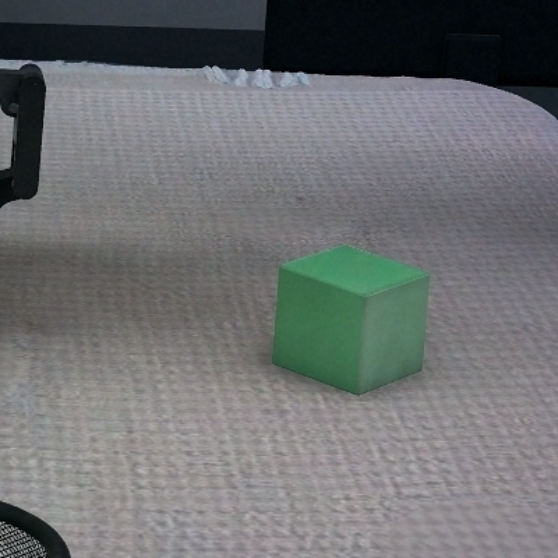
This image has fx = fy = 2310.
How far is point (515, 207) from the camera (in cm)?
135.2
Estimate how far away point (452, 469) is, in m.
0.986
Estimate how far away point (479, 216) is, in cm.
133.0
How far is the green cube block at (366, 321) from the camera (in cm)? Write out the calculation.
True size ≈ 7.0 cm
Edges: (276, 314), (425, 326)
Size in the image = √((425 - 276)² + (326 - 314)²) = 149 px
Depth = focal length × true size / size in the image = 2310 × 7.0 / 149 = 108.5 cm
